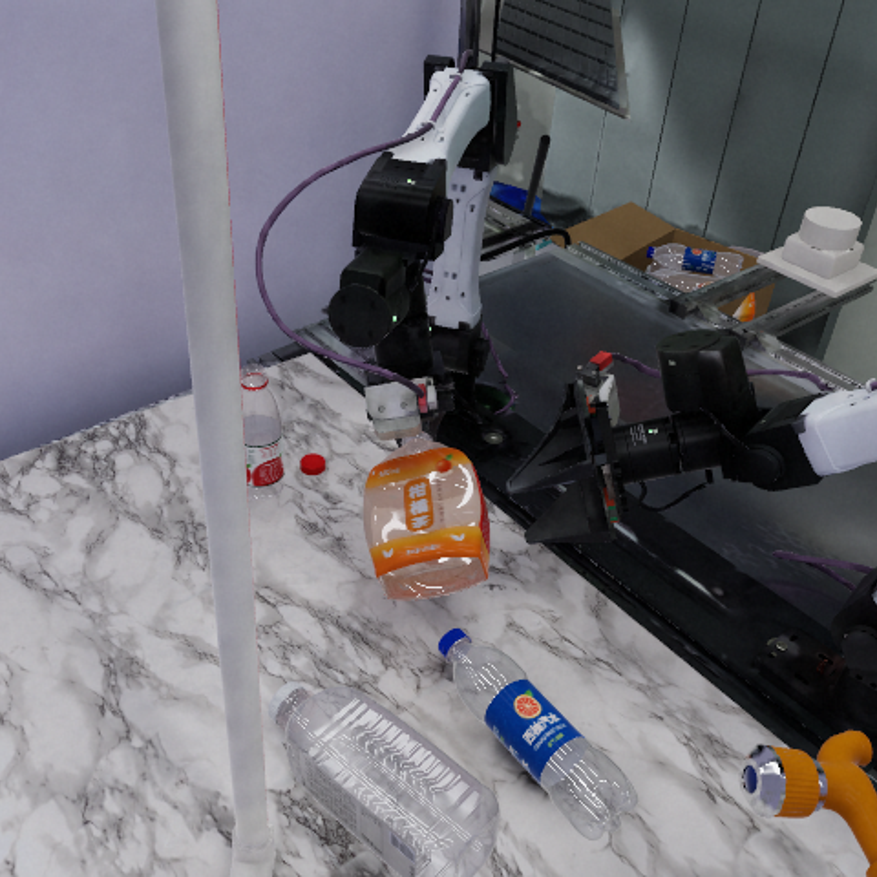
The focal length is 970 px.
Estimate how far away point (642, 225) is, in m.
2.675
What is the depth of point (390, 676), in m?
0.962
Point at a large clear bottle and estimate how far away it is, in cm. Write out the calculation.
Position in the image: (408, 799)
Opposite edges: (281, 701), (484, 864)
Size in pixels = √((484 - 281)² + (864 - 701)²) = 260 px
Physical size ≈ 22.0 cm
Distance = focal length × physical size / size in pixels = 970 × 22.0 / 260 = 82.1 cm
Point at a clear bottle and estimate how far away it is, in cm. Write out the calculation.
Position in the image: (545, 737)
Opposite edges: (455, 638), (621, 825)
Size in pixels = √((621 - 455)² + (825 - 638)²) = 250 px
Physical size ≈ 22.3 cm
Distance = focal length × physical size / size in pixels = 970 × 22.3 / 250 = 86.5 cm
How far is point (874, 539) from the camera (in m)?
1.140
